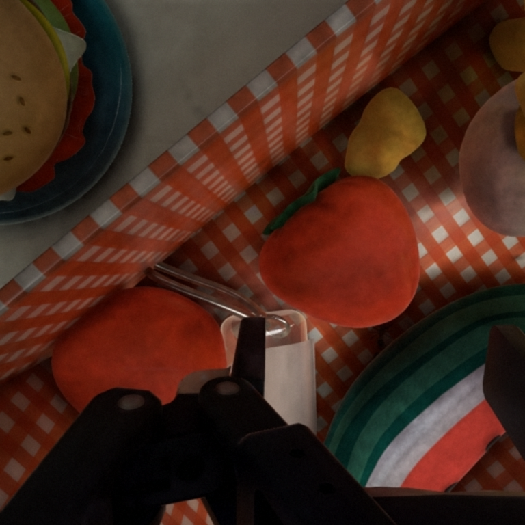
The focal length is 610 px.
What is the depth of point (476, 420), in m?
0.198
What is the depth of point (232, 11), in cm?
21.9
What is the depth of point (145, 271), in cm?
20.9
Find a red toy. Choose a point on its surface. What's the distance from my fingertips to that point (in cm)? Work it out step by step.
Where the fingertips would meet: at (371, 341), depth ≈ 17.2 cm
Red toy: at (336, 240), depth ≈ 18.5 cm
Ahead = object depth - fingertip depth = 18.5 - 17.2 = 1.3 cm
Right of the fingertips ≈ -0.8 cm
Down from the fingertips ≈ -2.9 cm
Total distance = √(ahead² + right² + down²) = √(1.3² + (-0.8)² + (-2.9)²) = 3.3 cm
